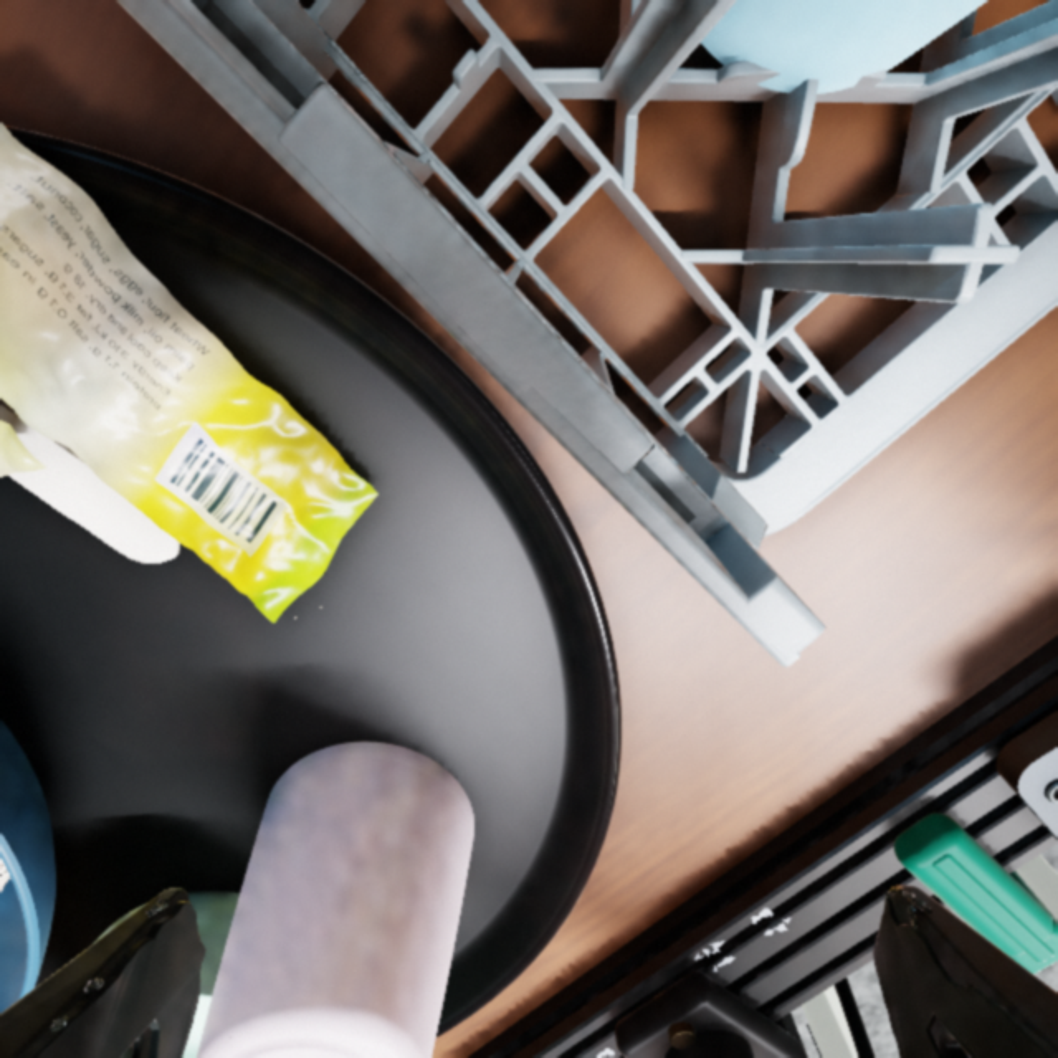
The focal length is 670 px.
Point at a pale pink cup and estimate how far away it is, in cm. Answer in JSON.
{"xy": [356, 964], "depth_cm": 16.7}
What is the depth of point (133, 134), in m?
0.167
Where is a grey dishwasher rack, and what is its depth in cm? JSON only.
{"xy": [698, 509], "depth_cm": 12.6}
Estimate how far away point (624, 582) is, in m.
0.219
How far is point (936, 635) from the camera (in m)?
0.232
